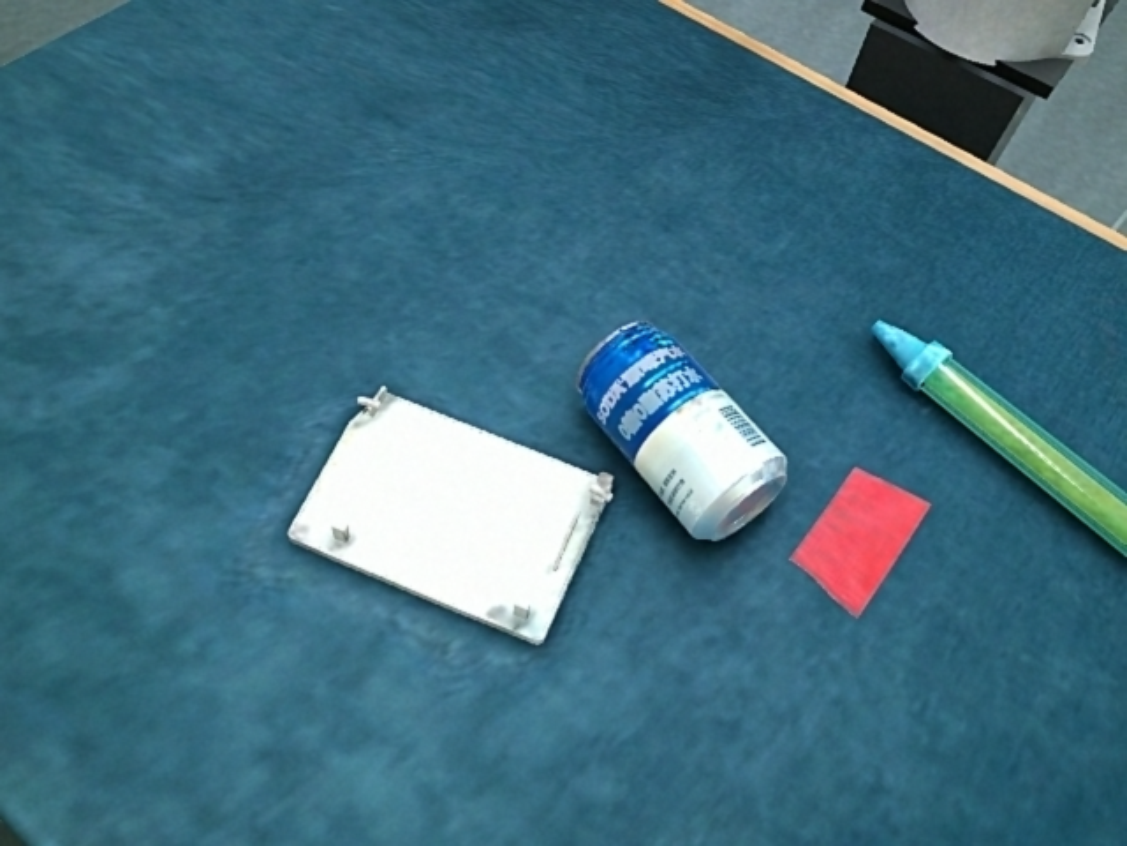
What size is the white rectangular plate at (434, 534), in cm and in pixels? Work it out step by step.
Real size ≈ 14.9 cm
Edge pixels: (329, 458), (579, 562)
Size in the image = √((579 - 329)² + (562 - 458)²) = 271 px
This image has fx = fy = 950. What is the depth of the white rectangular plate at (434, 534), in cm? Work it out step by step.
Depth = focal length · real size / size in the image = 950 · 14.9 / 271 = 52.2 cm
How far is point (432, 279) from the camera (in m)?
0.607
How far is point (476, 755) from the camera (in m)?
0.451
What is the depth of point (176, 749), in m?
0.441
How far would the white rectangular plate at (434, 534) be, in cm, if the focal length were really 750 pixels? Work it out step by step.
Depth = focal length · real size / size in the image = 750 · 14.9 / 271 = 41.2 cm
